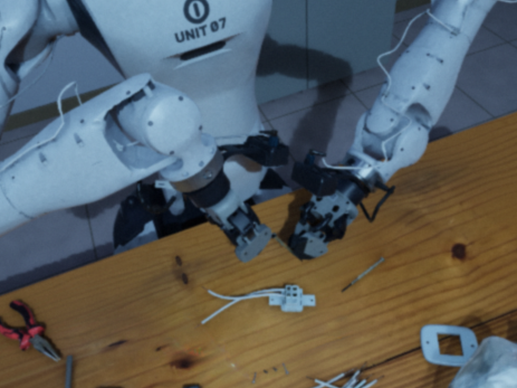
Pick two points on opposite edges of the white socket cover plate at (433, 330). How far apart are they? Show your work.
True size ≈ 6.4 cm
Edge pixels: (446, 365), (449, 325)
Size in the image = sqrt((449 - 446)^2 + (365 - 325)^2) = 40 px
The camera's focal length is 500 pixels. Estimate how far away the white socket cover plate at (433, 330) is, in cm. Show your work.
Distance = focal length * true size / size in the image = 500 * 6.4 / 40 = 80.0 cm
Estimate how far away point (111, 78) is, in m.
2.586
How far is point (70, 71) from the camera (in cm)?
248.2
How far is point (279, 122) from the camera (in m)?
2.372
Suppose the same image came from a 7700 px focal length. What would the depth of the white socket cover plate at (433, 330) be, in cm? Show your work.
Distance = focal length * true size / size in the image = 7700 * 6.4 / 40 = 1232.0 cm
